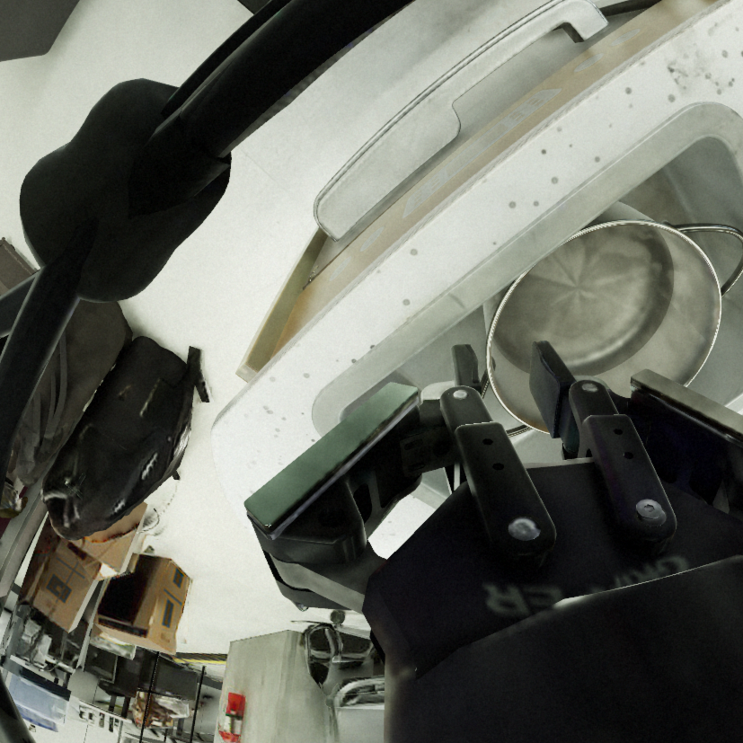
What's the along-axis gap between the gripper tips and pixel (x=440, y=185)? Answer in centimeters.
6.0 cm
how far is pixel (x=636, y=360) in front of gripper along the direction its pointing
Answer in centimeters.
7.6 cm
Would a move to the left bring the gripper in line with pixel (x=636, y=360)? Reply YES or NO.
NO
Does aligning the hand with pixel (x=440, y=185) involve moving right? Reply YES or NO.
NO
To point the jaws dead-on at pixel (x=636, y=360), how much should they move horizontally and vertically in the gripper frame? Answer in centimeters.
10.5 cm right, then 3.8 cm down
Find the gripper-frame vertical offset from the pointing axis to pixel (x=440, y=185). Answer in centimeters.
6.5 cm up
